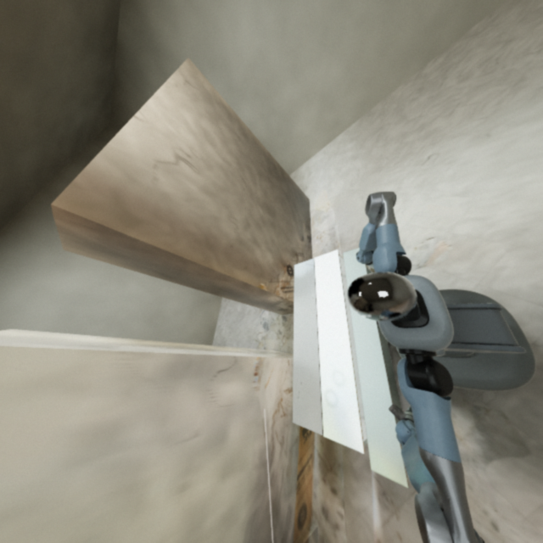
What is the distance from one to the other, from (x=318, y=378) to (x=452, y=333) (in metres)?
0.93

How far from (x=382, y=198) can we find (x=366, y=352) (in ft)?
3.00

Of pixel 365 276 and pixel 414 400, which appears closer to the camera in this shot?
pixel 365 276

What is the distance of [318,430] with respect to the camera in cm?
106.6

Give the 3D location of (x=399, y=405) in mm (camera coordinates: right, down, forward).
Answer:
(925, 975, 1177)

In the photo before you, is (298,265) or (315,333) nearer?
(315,333)

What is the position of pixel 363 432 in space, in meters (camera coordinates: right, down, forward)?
(0.596, 1.041, 1.052)

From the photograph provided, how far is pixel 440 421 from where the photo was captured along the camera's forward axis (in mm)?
458

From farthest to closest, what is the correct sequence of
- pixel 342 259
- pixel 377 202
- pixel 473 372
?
pixel 342 259 > pixel 473 372 > pixel 377 202

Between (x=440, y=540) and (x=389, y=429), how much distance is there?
1.858 feet

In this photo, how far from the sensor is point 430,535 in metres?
0.38

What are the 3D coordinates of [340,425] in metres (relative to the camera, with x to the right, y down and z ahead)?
(0.424, 0.944, 0.996)

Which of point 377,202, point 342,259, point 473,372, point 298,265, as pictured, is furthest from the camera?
point 298,265

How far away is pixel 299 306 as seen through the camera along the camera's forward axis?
1.52 m

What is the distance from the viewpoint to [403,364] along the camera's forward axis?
0.57m

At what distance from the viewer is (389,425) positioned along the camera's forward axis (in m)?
0.85

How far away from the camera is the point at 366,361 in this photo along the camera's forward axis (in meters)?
1.02

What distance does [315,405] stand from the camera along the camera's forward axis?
1134 millimetres

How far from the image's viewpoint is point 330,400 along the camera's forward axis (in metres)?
1.08

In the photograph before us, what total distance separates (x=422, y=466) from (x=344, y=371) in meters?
0.56

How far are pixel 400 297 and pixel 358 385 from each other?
1399 mm

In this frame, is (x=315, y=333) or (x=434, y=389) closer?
(x=434, y=389)

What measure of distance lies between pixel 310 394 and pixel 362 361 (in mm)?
461
